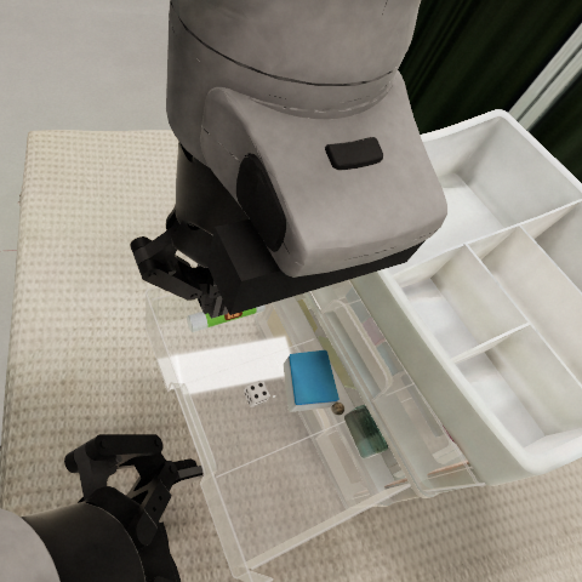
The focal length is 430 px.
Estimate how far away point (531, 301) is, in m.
0.281
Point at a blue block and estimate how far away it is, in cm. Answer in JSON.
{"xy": [314, 391], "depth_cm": 34.6}
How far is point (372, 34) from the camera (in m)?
0.127
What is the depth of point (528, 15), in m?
0.602
